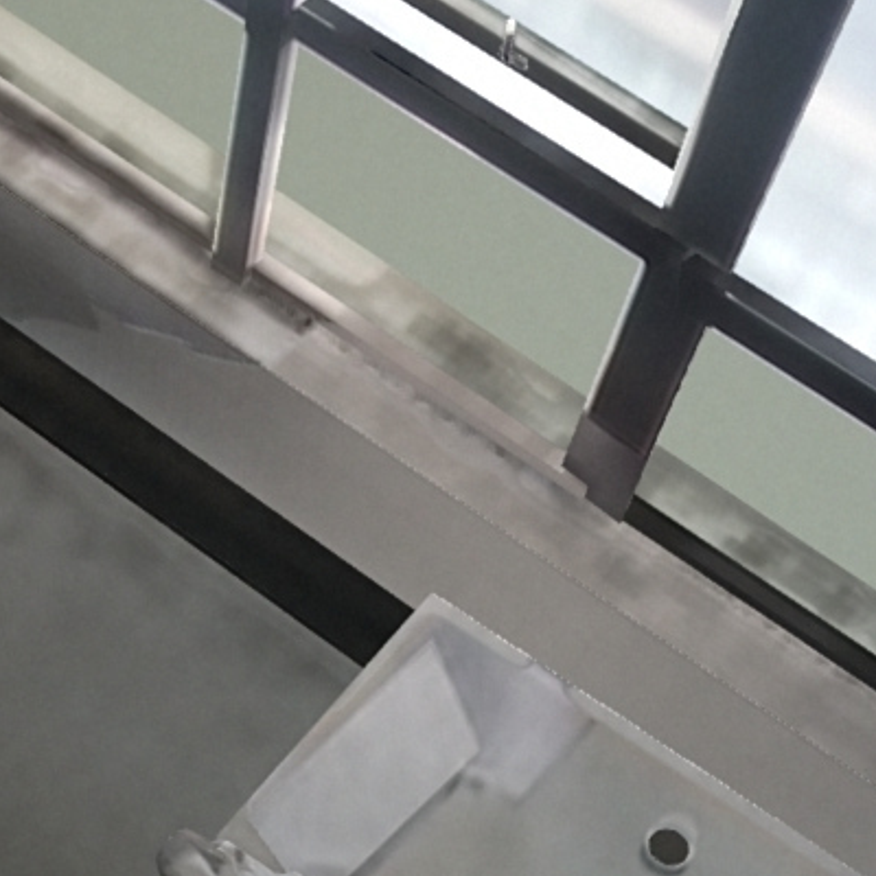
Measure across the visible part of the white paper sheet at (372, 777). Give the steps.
Real span ≈ 16.2 cm
Edge pixels: (333, 736), (409, 816)
Span in the image = √((409 - 333)² + (816 - 736)²) = 110 px
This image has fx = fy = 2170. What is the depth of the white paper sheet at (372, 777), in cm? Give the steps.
Depth = focal length × real span / span in the image = 2170 × 16.2 / 110 = 319.6 cm
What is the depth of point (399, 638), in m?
3.193
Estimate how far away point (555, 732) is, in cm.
313.9
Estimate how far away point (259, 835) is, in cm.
299.7
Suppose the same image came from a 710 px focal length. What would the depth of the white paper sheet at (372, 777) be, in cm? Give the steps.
Depth = focal length × real span / span in the image = 710 × 16.2 / 110 = 104.6 cm
